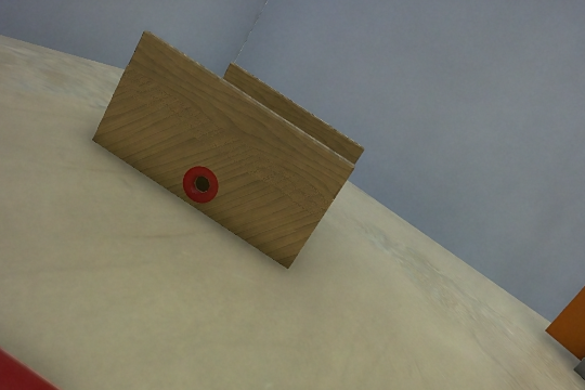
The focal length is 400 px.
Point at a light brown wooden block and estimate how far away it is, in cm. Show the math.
Position in the image: (168, 105)
Edge pixels: (122, 75), (327, 209)
Size in pixels = √((327 − 122)² + (209 − 75)²) = 245 px
True size ≈ 10.7 cm
Depth = focal length × true size ÷ size in pixels = 400 × 10.7 ÷ 245 = 17.5 cm
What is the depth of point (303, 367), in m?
0.129
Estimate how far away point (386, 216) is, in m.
0.407
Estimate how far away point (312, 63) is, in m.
0.498
